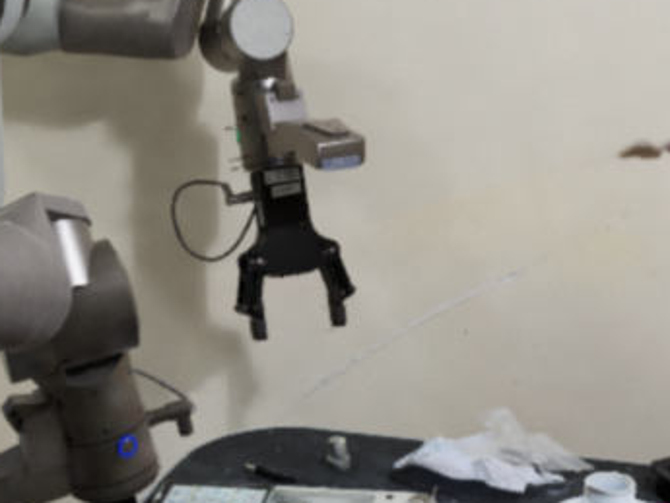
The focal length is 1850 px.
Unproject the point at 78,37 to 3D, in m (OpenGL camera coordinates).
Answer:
(-0.232, 0.194, -1.669)

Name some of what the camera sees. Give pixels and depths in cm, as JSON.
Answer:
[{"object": "crumpled white paper", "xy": [490, 463], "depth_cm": 157.8}]

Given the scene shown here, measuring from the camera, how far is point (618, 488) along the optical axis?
1.134 meters

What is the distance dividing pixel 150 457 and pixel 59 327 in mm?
133

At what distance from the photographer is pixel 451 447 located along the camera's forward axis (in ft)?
5.237

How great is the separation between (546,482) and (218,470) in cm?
28.8

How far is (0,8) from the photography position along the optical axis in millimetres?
1431

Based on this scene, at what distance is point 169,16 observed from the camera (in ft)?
5.368

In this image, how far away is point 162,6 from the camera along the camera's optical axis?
163.8 centimetres

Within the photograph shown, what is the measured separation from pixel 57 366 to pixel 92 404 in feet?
0.107

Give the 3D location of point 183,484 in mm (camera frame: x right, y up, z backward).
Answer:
(-127, -196, -1541)

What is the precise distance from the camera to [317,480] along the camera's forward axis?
1617 millimetres

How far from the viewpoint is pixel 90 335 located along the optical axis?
1.047 m

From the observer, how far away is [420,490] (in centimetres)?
160.1
